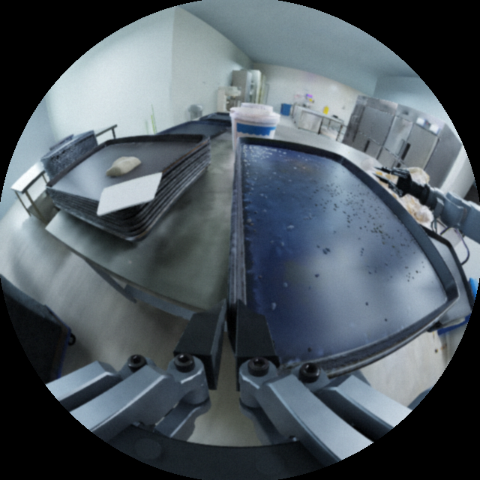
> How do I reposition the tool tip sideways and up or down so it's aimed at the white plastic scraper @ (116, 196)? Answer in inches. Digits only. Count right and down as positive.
-8.4, -4.2
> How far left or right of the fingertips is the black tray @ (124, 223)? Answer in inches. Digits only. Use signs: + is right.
-8.4
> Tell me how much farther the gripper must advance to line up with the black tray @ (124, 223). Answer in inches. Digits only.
6.4
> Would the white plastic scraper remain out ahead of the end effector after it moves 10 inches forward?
No
